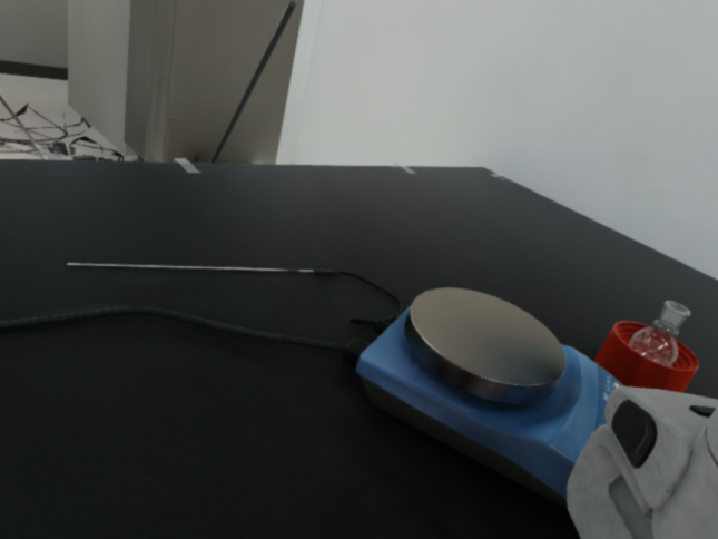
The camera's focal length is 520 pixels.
### Which sits closer to the camera, pixel (245, 447) or pixel (107, 174), in this frame?
pixel (245, 447)

### Looking at this photo, what's the depth of the blue hotplate stirrer located at (495, 401)?
15.6 inches

### camera to pixel (387, 266) distance pls
27.3 inches

